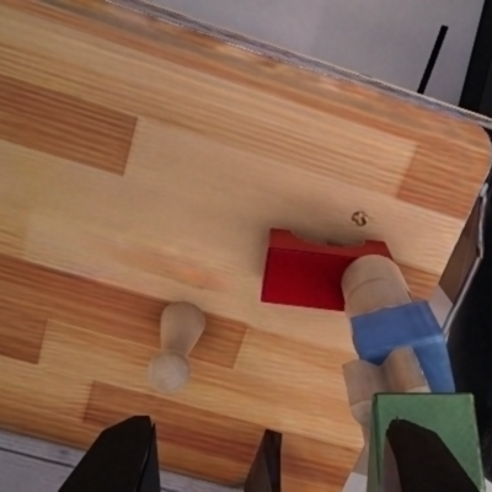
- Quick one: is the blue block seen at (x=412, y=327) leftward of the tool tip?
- no
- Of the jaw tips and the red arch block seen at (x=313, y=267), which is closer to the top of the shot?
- the red arch block seen at (x=313, y=267)
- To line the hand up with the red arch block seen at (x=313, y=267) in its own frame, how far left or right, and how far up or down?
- right by 1.9 cm, down by 2.0 cm
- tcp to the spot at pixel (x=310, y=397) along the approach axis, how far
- around 18.0 cm
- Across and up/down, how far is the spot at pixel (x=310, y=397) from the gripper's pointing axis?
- right by 2.2 cm, down by 11.5 cm
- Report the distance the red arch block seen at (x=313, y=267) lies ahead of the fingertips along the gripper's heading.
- around 15.3 cm
